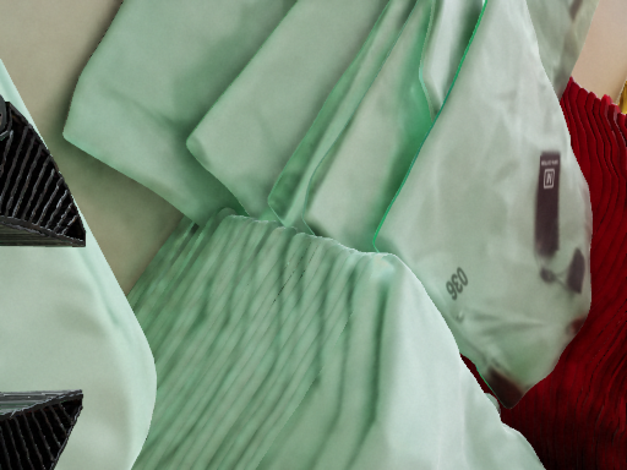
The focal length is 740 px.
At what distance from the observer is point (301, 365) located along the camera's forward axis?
1.432ft

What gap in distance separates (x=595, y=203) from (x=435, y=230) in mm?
388

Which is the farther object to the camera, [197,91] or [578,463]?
[578,463]

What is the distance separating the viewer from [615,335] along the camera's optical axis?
78.1cm

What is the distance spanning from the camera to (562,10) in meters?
0.856

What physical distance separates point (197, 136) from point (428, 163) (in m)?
0.170

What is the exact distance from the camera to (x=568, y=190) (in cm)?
78.8

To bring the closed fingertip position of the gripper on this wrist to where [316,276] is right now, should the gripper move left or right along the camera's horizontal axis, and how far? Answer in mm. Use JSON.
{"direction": "right", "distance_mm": 73}

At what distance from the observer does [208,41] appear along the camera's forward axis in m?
0.521

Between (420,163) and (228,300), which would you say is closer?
(228,300)

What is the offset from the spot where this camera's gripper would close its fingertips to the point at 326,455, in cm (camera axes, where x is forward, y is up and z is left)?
(21.6, -10.0, -7.8)

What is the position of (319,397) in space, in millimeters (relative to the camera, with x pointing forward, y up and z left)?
(421, -92, -3)

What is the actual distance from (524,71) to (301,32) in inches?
8.61

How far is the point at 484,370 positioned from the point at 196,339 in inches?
13.38

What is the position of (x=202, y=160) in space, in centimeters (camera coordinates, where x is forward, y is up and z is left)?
(50.3, 5.0, 7.5)

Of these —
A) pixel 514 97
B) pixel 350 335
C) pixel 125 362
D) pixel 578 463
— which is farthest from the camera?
pixel 578 463

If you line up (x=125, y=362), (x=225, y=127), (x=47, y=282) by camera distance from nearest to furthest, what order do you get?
(x=47, y=282) < (x=125, y=362) < (x=225, y=127)

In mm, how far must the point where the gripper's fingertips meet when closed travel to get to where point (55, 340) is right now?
122

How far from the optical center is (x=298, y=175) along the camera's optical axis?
0.539 metres

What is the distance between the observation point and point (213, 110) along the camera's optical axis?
0.507 m

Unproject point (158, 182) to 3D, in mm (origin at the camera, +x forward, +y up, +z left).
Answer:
(498, 35, 104)

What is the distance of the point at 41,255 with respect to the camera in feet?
0.977

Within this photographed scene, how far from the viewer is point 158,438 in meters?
0.449

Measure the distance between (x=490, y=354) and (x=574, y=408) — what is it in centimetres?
20.5

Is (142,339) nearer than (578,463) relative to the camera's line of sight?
Yes

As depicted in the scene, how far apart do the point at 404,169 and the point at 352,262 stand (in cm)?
13.7

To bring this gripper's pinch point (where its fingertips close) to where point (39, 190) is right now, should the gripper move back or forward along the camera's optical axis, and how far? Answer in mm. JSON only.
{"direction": "back", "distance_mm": 23}
